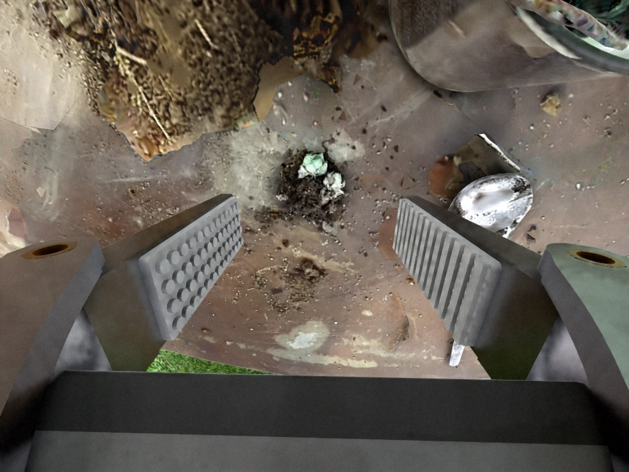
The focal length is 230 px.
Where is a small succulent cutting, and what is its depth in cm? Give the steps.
Position in the image: (312, 169)
Opposite edges: (307, 218), (316, 152)
Size in pixels = sqrt((316 - 307)**2 + (218 - 152)**2) = 67 px
Real size ~ 4.7 cm
Depth = focal length * real size / size in pixels = 230 * 4.7 / 67 = 16.1 cm
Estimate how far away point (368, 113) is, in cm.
16.0
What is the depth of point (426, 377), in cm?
28.1
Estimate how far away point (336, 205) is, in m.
0.186
